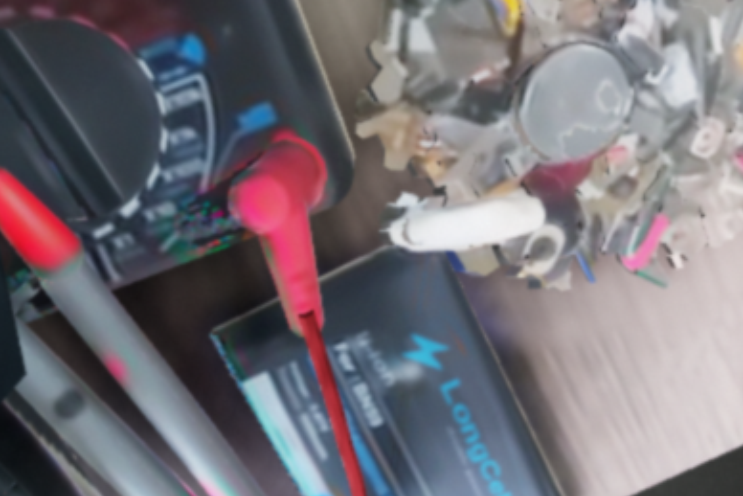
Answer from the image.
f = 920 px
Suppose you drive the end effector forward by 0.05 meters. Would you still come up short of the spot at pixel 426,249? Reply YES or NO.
YES
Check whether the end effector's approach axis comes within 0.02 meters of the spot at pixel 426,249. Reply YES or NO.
NO
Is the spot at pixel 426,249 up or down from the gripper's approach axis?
down
